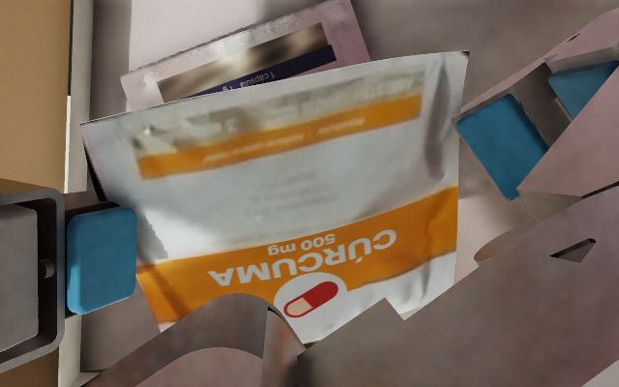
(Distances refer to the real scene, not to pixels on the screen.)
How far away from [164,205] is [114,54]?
0.335 feet

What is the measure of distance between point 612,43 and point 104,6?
184 mm

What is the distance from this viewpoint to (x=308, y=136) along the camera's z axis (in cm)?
14.8

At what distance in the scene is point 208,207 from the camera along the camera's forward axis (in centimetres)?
15.5

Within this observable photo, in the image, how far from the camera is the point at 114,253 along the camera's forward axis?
14.6cm

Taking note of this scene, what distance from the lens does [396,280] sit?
0.189 meters

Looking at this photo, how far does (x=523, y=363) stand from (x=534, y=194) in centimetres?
2.6

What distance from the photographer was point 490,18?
0.241 meters

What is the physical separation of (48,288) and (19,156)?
11.7 centimetres

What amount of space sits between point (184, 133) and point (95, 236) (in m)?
0.029

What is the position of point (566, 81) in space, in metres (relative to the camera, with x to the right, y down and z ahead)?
(0.044, -0.019, 0.112)

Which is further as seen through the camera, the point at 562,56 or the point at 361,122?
the point at 361,122

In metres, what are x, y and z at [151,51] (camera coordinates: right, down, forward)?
(-0.056, -0.050, 0.234)

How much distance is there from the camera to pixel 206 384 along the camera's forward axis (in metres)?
0.033

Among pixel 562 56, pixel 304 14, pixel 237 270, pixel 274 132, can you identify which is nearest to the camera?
pixel 562 56

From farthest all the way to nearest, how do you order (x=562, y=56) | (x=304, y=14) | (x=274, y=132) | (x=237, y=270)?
(x=304, y=14) > (x=237, y=270) > (x=274, y=132) > (x=562, y=56)

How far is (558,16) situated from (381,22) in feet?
0.216

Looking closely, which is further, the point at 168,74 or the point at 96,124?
the point at 168,74

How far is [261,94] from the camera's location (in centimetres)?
13.7

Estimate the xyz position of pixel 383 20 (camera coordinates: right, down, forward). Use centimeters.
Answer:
(2.7, -6.2, 23.8)

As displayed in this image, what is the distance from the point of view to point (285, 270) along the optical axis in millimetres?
173

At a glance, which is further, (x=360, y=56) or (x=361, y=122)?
(x=360, y=56)

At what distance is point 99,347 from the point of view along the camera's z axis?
0.814ft
